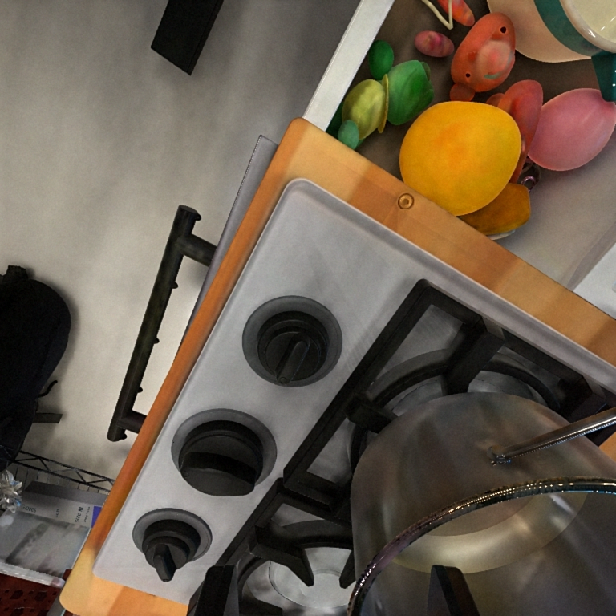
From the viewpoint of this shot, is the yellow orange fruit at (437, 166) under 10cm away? No
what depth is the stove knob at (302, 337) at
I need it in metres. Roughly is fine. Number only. 0.15
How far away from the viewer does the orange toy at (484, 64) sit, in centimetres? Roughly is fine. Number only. 19
